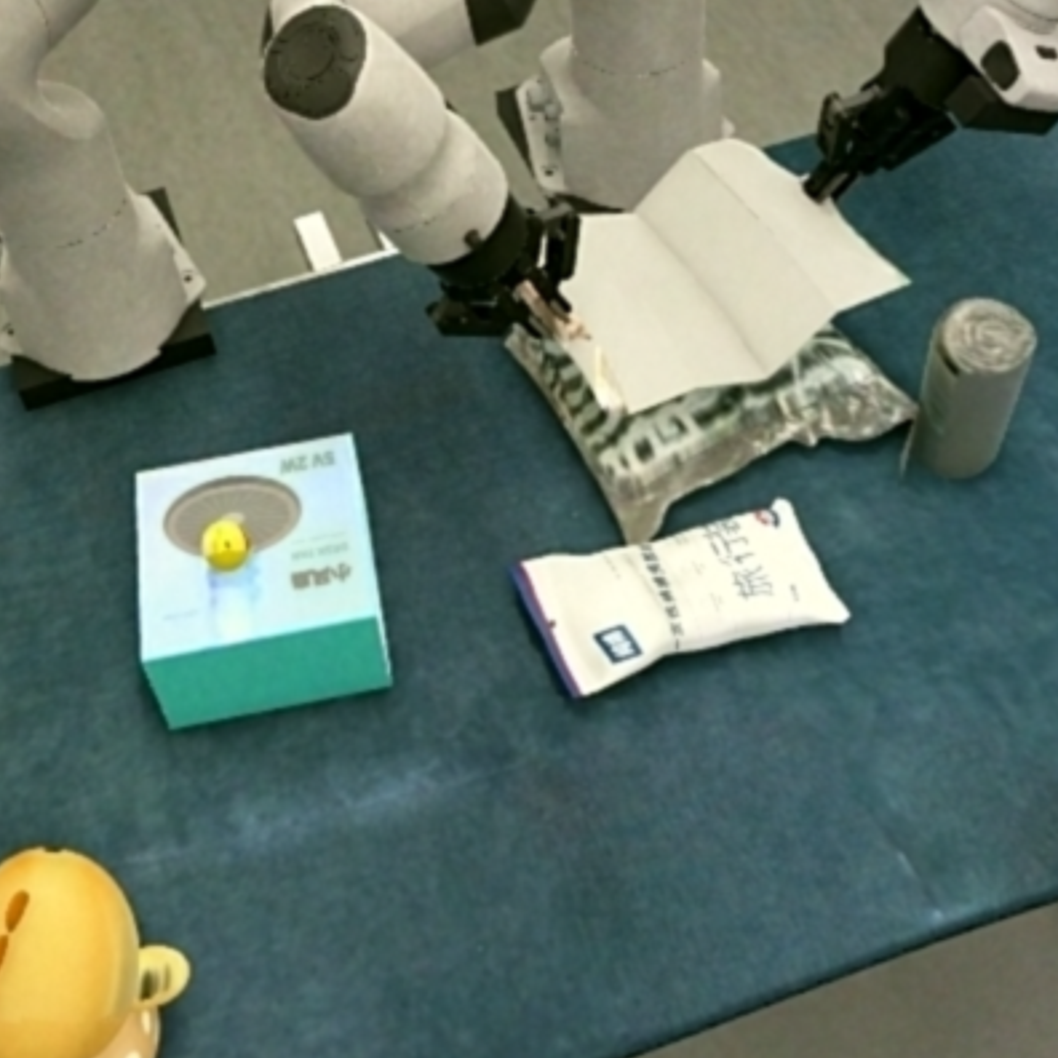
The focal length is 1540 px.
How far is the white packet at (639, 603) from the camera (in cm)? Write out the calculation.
Real size ≈ 20.0 cm
Opposite edges: (540, 632), (812, 555)
Size in the image = √((812 - 540)² + (632 - 555)²) = 283 px
Depth = focal length × real size / size in the image = 1540 × 20.0 / 283 = 108.8 cm
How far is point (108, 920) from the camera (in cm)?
85.2
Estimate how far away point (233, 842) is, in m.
1.040
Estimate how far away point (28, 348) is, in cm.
132.0
